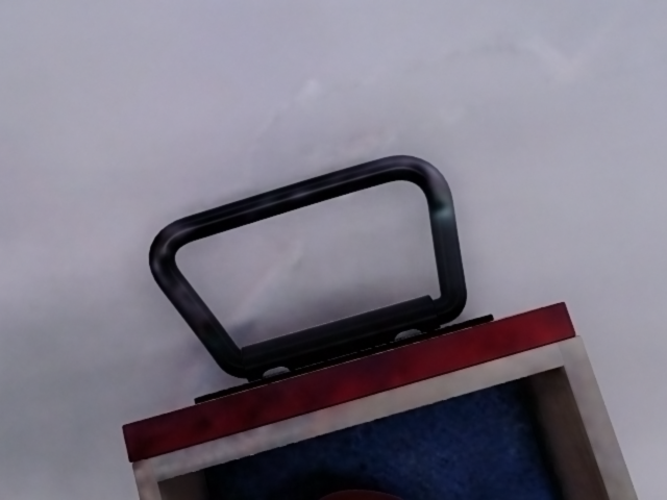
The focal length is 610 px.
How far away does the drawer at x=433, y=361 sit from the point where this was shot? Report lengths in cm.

14.9 cm

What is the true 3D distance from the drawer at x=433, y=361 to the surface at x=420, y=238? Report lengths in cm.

10.1 cm

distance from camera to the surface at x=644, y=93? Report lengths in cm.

25.3 cm

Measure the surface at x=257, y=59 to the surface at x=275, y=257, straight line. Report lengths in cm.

8.5 cm

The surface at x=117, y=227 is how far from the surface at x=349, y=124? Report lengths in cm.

10.4 cm

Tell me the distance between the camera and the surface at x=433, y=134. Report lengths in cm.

25.2 cm

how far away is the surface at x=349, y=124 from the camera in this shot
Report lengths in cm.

25.3 cm

